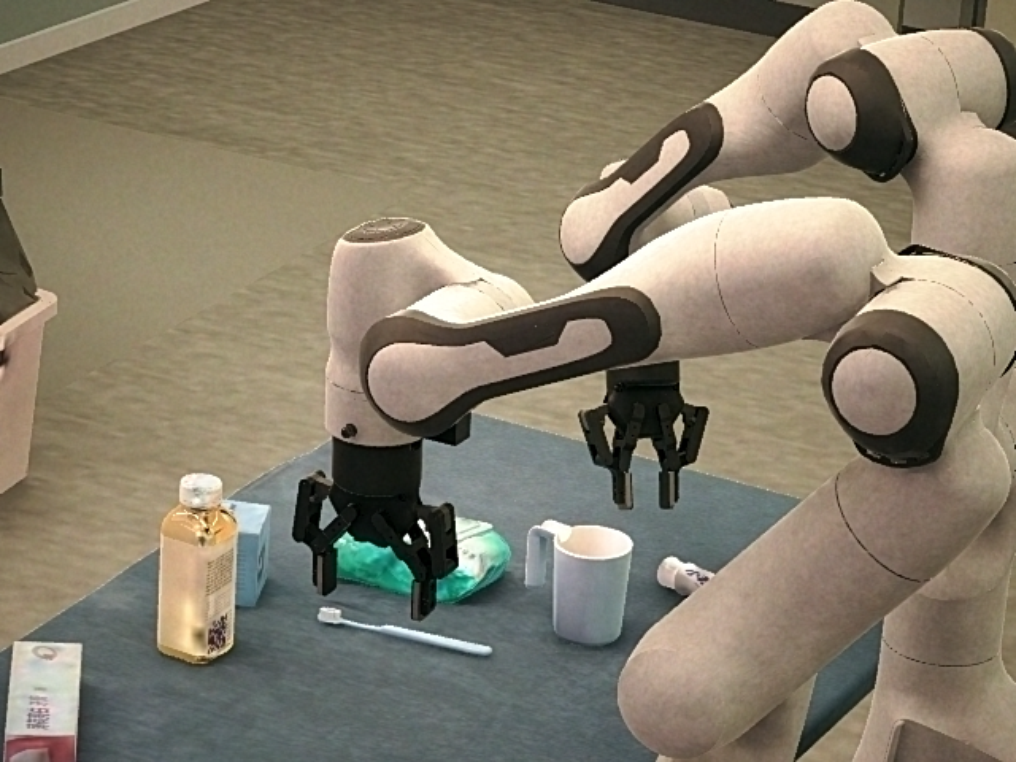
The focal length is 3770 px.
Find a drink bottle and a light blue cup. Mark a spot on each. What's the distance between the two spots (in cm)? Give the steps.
Drink bottle: pixel (183, 600), depth ≈ 368.3 cm
Light blue cup: pixel (597, 554), depth ≈ 381.7 cm
Gap in the image plane ≈ 40.9 cm
Depth gap = 381.7 − 368.3 = 13.4 cm
Total distance = √(gap in the image plane² + depth gap²) = √(40.9² + 13.4²) = 43.0 cm
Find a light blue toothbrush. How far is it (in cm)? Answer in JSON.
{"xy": [427, 638], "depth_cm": 376.7}
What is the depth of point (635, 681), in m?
2.928
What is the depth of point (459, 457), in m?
4.210
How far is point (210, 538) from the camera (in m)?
3.654
